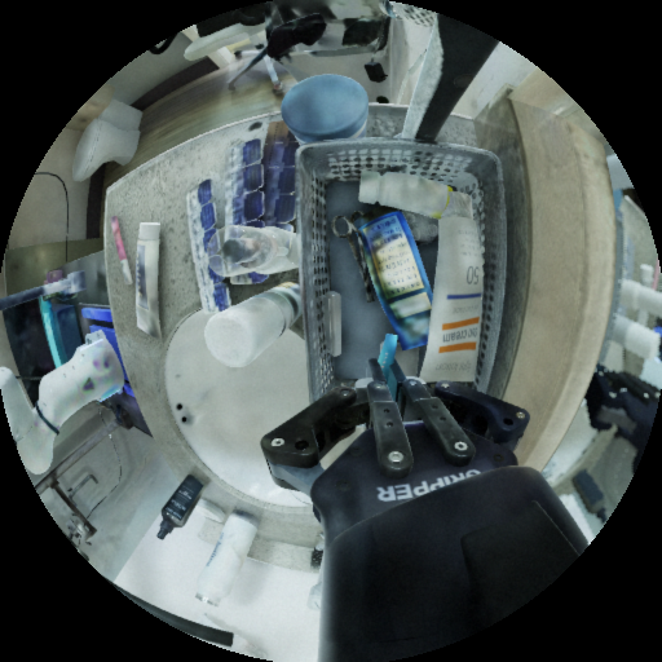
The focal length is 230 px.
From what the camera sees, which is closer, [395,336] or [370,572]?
[370,572]

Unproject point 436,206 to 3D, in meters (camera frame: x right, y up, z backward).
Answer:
(0.082, 0.097, -0.148)

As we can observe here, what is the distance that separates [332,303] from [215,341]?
104 mm

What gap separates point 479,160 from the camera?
121 millimetres

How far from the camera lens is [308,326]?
170 millimetres

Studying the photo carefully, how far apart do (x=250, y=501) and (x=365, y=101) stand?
633 mm

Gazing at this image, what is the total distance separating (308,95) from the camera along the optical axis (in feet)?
0.378

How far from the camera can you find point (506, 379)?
144 mm

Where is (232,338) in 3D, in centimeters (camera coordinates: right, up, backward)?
(-5.1, -0.4, -11.1)

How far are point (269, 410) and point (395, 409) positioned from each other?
41.1 cm

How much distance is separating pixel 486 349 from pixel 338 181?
0.200 metres

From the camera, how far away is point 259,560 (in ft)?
1.240

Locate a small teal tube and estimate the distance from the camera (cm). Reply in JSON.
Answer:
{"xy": [385, 356], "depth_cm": 15.4}

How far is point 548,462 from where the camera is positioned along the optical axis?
8.5cm

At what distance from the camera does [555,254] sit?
0.084 m

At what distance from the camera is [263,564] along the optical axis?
1.240 feet

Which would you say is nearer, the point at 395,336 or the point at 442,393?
the point at 442,393

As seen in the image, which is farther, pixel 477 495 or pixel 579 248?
pixel 579 248

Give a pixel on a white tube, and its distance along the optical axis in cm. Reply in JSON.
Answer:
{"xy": [463, 317], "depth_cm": 16.1}
